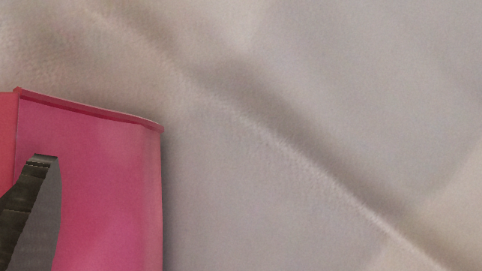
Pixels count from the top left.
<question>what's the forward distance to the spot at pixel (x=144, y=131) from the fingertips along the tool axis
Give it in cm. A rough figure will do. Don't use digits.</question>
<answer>six centimetres</answer>
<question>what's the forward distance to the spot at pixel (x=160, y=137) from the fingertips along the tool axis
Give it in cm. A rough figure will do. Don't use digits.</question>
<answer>seven centimetres</answer>
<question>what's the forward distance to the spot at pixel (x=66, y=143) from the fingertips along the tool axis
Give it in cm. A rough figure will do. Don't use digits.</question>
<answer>four centimetres</answer>
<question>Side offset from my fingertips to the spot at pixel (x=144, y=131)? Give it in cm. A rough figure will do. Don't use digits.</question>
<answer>three centimetres left</answer>
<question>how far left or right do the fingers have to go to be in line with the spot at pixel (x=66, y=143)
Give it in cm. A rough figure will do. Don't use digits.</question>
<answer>four centimetres left</answer>
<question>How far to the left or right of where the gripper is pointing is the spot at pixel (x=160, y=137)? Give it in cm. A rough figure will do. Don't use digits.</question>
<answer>three centimetres left</answer>
